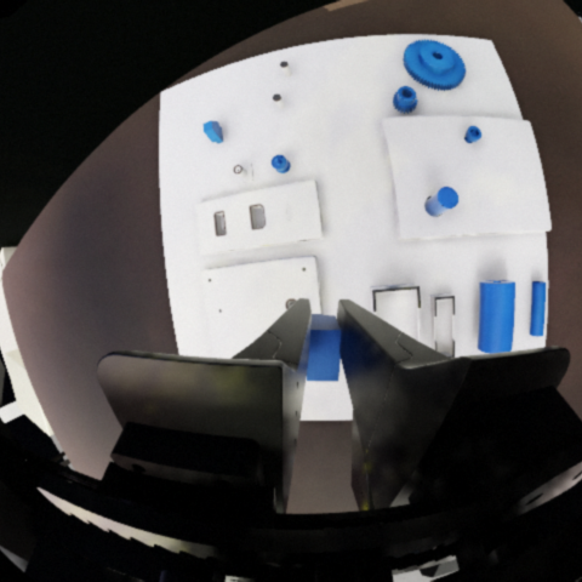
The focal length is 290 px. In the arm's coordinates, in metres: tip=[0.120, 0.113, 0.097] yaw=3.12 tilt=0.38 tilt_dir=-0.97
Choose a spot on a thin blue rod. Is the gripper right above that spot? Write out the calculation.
Thin blue rod: at (536, 332)
Going straight down, the gripper lands at: (341, 280)
Gap right in the image ≈ 0.189 m
Gap up in the image ≈ -0.035 m
Image right, in the arm's axes = (cos(yaw), sin(yaw)) = (cos(3.12), sin(3.12)) = (-1.000, 0.022)
Image up, in the arm's axes = (-sin(yaw), cos(yaw)) = (-0.022, -1.000)
Move = gap right · image right + gap up · image up = 0.189 · (-1.000, 0.022) + (-0.035) · (-0.022, -1.000) = (-0.188, 0.039) m
Goal = tip + move = (0.120, 0.113) + (-0.188, 0.039) = (-0.068, 0.152) m
Length of the move = √((-0.188)² + 0.039²) = 0.192 m
Lined up (within 0.02 m)? 0.192 ≥ 0.02, so no
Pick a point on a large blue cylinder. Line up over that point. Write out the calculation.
Large blue cylinder: at (501, 303)
Going straight down, the gripper lands at: (341, 280)
Gap right in the image ≈ 0.132 m
Gap up in the image ≈ -0.007 m
Image right, in the arm's axes = (cos(yaw), sin(yaw)) = (cos(3.12), sin(3.12)) = (-1.000, 0.022)
Image up, in the arm's axes = (-sin(yaw), cos(yaw)) = (-0.022, -1.000)
Move = gap right · image right + gap up · image up = 0.132 · (-1.000, 0.022) + (-0.007) · (-0.022, -1.000) = (-0.132, 0.010) m
Goal = tip + move = (0.120, 0.113) + (-0.132, 0.010) = (-0.012, 0.123) m
Length of the move = √((-0.132)² + 0.010²) = 0.132 m
Lined up already (within 0.02 m)? 0.132 ≥ 0.02, so no
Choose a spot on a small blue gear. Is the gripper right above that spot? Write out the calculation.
Small blue gear: at (406, 93)
Going straight down, the gripper lands at: (341, 280)
Gap right in the image ≈ 0.057 m
Gap up in the image ≈ 0.169 m
Image right, in the arm's axes = (cos(yaw), sin(yaw)) = (cos(3.12), sin(3.12)) = (-1.000, 0.022)
Image up, in the arm's axes = (-sin(yaw), cos(yaw)) = (-0.022, -1.000)
Move = gap right · image right + gap up · image up = 0.057 · (-1.000, 0.022) + 0.169 · (-0.022, -1.000) = (-0.061, -0.168) m
Goal = tip + move = (0.120, 0.113) + (-0.061, -0.168) = (0.059, -0.055) m
Length of the move = √((-0.061)² + (-0.168)²) = 0.179 m
Lined up (within 0.02 m)? 0.179 ≥ 0.02, so no
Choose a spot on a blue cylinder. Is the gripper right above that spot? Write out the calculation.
Blue cylinder: at (435, 204)
Going straight down, the gripper lands at: (341, 280)
Gap right in the image ≈ 0.070 m
Gap up in the image ≈ 0.063 m
Image right, in the arm's axes = (cos(yaw), sin(yaw)) = (cos(3.12), sin(3.12)) = (-1.000, 0.022)
Image up, in the arm's axes = (-sin(yaw), cos(yaw)) = (-0.022, -1.000)
Move = gap right · image right + gap up · image up = 0.070 · (-1.000, 0.022) + 0.063 · (-0.022, -1.000) = (-0.071, -0.061) m
Goal = tip + move = (0.120, 0.113) + (-0.071, -0.061) = (0.049, 0.052) m
Length of the move = √((-0.071)² + (-0.061)²) = 0.094 m
Lined up (within 0.02 m)? 0.094 ≥ 0.02, so no
